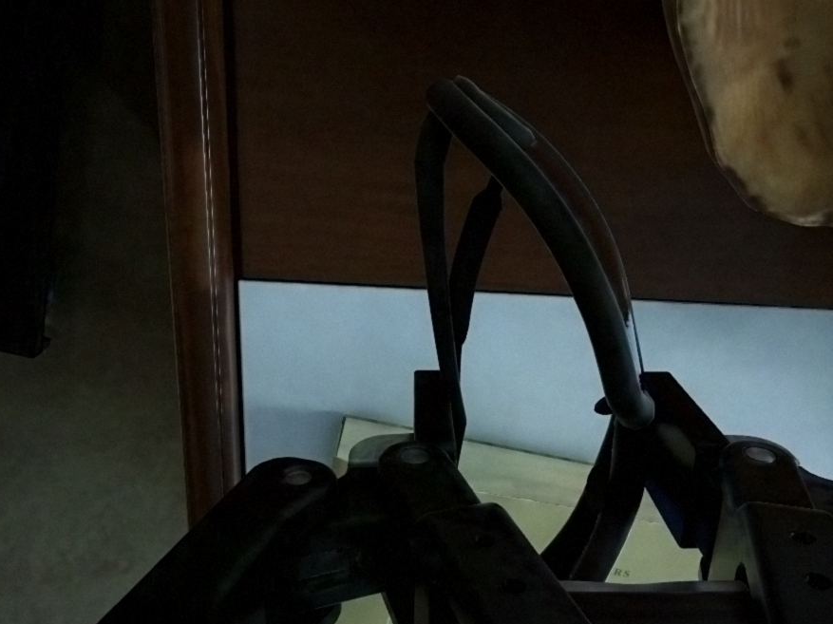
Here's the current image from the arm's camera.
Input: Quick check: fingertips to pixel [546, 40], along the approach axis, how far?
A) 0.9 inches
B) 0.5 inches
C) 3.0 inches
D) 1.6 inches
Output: C)
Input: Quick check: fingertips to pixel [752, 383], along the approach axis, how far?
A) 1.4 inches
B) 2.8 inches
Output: B)
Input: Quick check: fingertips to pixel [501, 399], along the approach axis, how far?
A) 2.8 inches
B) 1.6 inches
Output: A)
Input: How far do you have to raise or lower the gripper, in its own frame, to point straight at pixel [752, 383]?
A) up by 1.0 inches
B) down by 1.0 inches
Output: B)
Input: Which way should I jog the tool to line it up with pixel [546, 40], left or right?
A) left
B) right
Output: B)
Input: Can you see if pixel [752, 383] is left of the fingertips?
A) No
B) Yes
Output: A)
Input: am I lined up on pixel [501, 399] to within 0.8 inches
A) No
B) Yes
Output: A)
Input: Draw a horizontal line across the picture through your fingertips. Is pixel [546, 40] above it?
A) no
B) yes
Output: B)
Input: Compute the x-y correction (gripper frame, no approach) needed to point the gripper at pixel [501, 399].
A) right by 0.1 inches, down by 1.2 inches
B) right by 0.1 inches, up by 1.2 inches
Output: A)
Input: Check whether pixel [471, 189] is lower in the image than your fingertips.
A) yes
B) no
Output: B)
